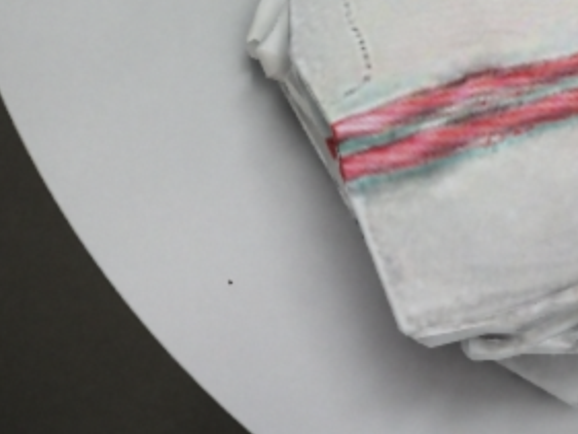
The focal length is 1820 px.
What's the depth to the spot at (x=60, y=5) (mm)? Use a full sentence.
The range from the camera to the spot at (x=60, y=5) is 847 millimeters.
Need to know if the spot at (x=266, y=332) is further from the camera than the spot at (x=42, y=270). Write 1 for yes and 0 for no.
0
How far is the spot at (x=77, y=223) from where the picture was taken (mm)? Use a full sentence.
The photo places the spot at (x=77, y=223) at a depth of 829 millimeters.
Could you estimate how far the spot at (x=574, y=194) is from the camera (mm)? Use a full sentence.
The depth of the spot at (x=574, y=194) is 735 millimeters.
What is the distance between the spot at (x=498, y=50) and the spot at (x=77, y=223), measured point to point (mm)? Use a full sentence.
The real-world distance between the spot at (x=498, y=50) and the spot at (x=77, y=223) is approximately 214 millimeters.
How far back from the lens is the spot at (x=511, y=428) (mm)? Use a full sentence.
From the viewpoint of this photo, the spot at (x=511, y=428) is 796 millimeters away.
